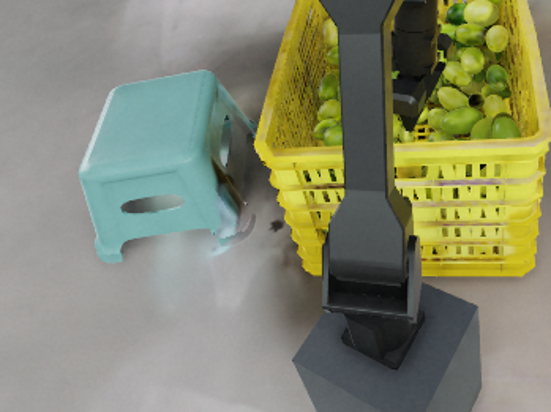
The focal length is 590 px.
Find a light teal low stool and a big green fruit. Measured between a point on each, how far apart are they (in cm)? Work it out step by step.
Light teal low stool: pixel (190, 112), depth ≈ 96.4 cm
Big green fruit: pixel (466, 120), depth ≈ 96.2 cm
Gap in the image plane ≈ 45.4 cm
Depth gap = 96.4 - 96.2 = 0.2 cm
Straight-line distance = √(gap in the image plane² + depth gap²) = √(45.4² + 0.2²) = 45.4 cm
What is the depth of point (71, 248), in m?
1.037
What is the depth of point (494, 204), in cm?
71.6
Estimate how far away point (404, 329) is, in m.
0.558
